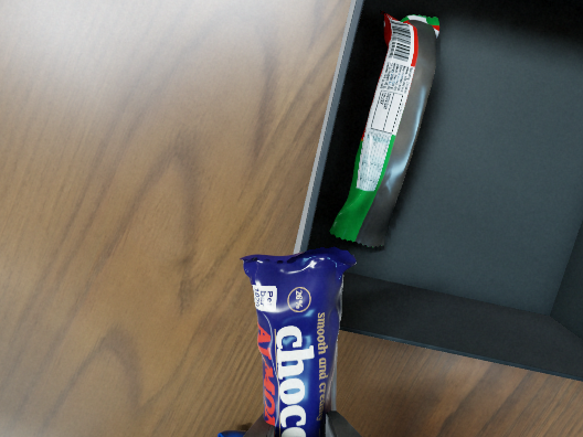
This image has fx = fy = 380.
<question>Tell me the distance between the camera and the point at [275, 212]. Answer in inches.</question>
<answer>10 inches from the camera.</answer>
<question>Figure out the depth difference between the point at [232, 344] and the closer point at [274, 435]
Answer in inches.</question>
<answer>5 inches farther.</answer>
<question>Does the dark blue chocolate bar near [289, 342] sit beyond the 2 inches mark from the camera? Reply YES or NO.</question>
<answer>YES</answer>
